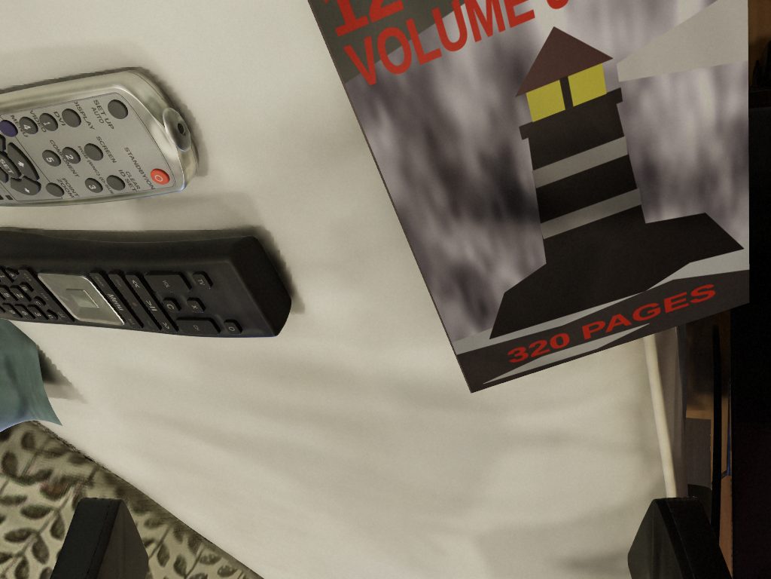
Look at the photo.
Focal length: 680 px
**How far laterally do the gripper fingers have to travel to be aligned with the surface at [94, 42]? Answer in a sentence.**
Taken left-right from the claw, the surface at [94, 42] is located 0.100 m to the left.

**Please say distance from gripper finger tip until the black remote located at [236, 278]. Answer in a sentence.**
From the fingertips, the distance to the black remote located at [236, 278] comes to 0.150 m.

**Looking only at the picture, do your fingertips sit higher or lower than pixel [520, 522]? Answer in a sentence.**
In the picture, the fingertips appear higher than pixel [520, 522].

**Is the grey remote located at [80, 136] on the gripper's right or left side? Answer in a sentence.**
For alignment with the grey remote located at [80, 136], the direction of travel is left.

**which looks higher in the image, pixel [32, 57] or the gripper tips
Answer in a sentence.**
Pixel [32, 57] is higher in the image.

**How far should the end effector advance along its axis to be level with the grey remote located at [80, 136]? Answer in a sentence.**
To be level with the grey remote located at [80, 136], the gripper must still advance 0.144 m.

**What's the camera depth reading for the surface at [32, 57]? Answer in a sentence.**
The photo places the surface at [32, 57] at a depth of 0.247 m.

